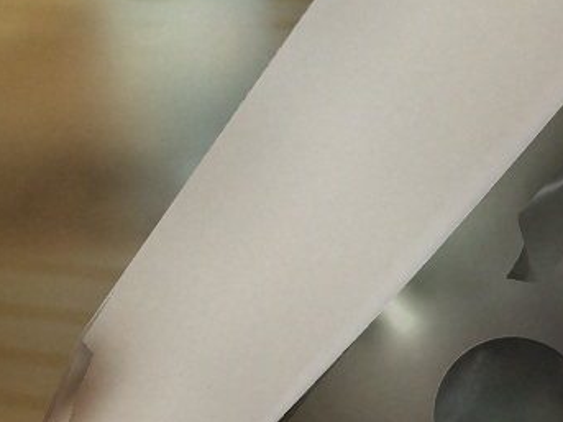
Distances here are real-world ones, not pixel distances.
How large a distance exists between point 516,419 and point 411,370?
27 mm

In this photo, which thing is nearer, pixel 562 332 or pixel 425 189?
pixel 425 189

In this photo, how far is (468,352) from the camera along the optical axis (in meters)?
0.41

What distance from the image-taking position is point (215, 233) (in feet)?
1.23

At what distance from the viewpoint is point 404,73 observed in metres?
0.37

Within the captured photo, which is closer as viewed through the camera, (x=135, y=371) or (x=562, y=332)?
(x=135, y=371)

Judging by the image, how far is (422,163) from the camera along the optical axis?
36.8cm

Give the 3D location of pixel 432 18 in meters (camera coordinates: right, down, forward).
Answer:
(0.019, -0.024, 0.372)

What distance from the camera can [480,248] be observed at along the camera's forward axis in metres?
0.43

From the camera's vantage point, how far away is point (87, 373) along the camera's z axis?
1.231ft

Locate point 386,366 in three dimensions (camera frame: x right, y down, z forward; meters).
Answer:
(0.015, 0.023, 0.432)

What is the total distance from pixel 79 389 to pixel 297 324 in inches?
1.17

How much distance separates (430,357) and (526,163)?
3.2cm

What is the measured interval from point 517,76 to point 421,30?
1.4 cm

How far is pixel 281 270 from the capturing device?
1.214ft

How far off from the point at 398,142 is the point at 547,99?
0.76 inches

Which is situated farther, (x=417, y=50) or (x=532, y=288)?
(x=532, y=288)

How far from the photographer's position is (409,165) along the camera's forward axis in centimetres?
36.8

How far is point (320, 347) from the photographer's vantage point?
14.41 inches

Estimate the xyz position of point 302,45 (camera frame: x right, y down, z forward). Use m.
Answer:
(0.003, -0.021, 0.377)

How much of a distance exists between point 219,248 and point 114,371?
20mm
